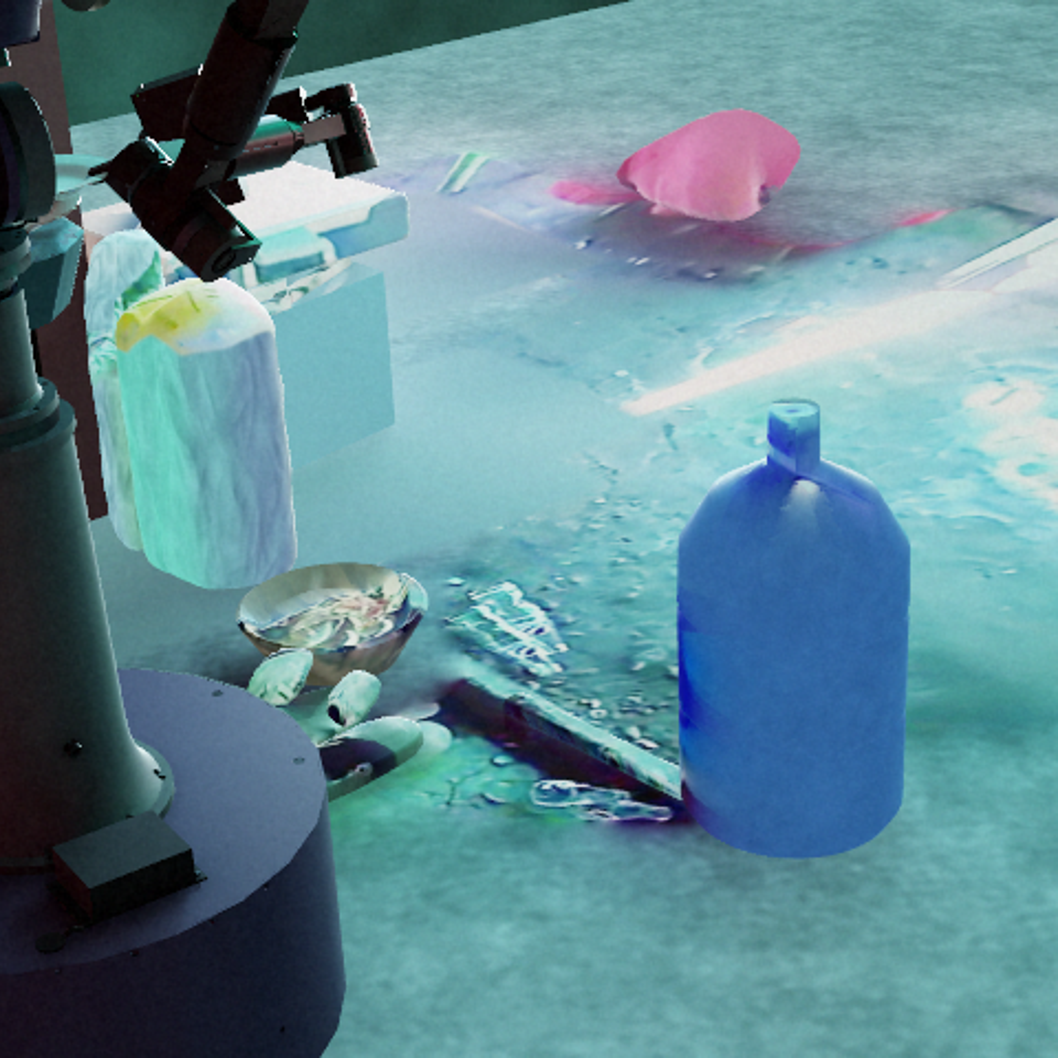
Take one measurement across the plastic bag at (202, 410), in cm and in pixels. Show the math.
True size ≈ 46.2 cm
Edge pixels: (188, 278), (223, 588)
Size in the image = √((223 - 188)² + (588 - 278)²) = 312 px
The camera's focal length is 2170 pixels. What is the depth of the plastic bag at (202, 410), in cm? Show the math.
Depth = focal length × true size / size in the image = 2170 × 46.2 / 312 = 321.3 cm
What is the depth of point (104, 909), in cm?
199.3
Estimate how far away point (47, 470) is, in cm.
197.7
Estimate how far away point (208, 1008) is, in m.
2.02
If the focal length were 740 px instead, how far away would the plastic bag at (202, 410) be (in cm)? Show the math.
Depth = focal length × true size / size in the image = 740 × 46.2 / 312 = 109.6 cm
